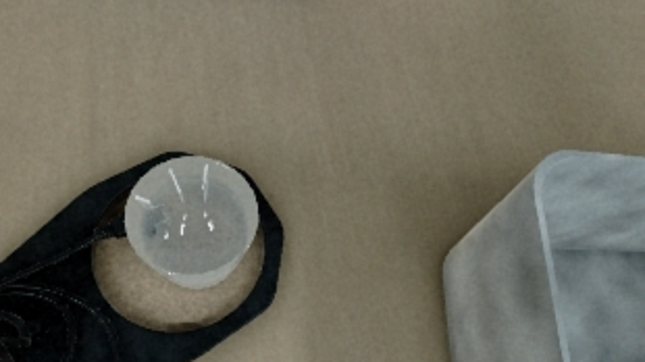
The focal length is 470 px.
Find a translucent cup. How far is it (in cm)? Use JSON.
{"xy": [198, 192], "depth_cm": 32.5}
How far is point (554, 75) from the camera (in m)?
0.501
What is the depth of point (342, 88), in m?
0.429
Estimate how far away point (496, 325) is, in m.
0.295
